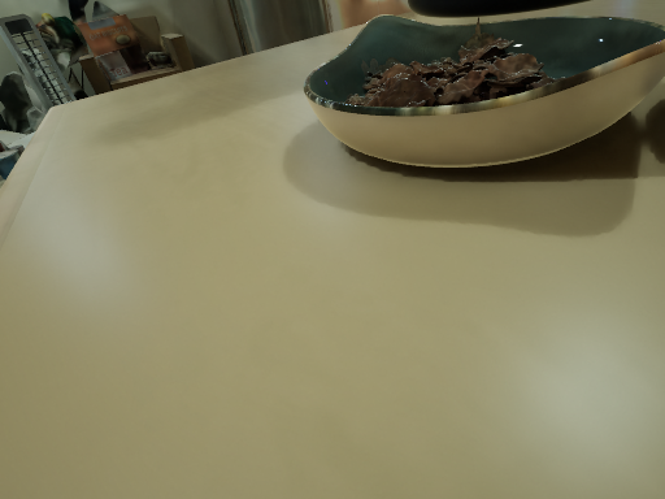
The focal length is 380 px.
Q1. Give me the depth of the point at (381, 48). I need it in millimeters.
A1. around 275 mm

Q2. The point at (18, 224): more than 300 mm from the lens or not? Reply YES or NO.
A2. NO

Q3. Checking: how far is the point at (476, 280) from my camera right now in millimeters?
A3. around 118 mm

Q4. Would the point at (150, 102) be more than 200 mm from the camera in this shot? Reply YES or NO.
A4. YES

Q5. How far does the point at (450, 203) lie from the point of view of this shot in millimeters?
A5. around 155 mm

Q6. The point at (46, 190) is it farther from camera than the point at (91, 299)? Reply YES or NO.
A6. YES

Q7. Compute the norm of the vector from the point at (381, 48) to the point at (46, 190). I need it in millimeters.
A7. around 249 mm

